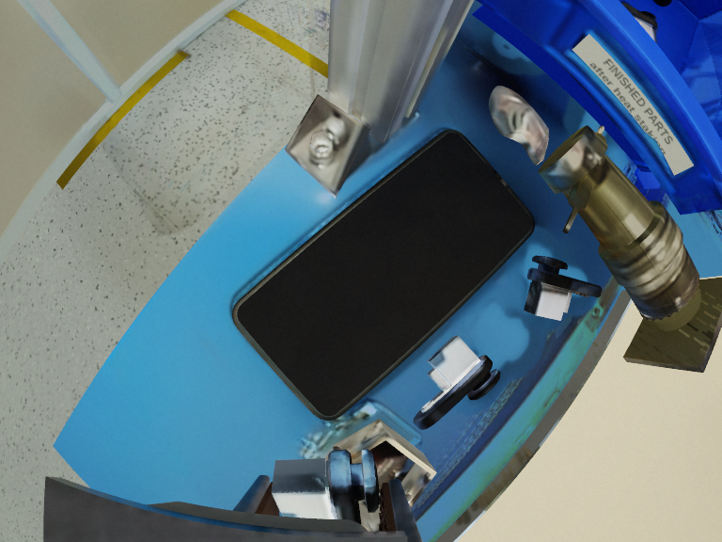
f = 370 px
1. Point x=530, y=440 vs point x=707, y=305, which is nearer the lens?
point x=707, y=305
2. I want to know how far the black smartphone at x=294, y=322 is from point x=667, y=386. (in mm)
191 mm
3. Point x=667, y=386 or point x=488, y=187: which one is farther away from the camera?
point x=488, y=187
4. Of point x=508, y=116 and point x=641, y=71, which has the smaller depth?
point x=641, y=71
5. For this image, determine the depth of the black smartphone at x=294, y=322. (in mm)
184 mm
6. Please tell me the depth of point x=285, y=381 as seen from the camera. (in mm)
181 mm
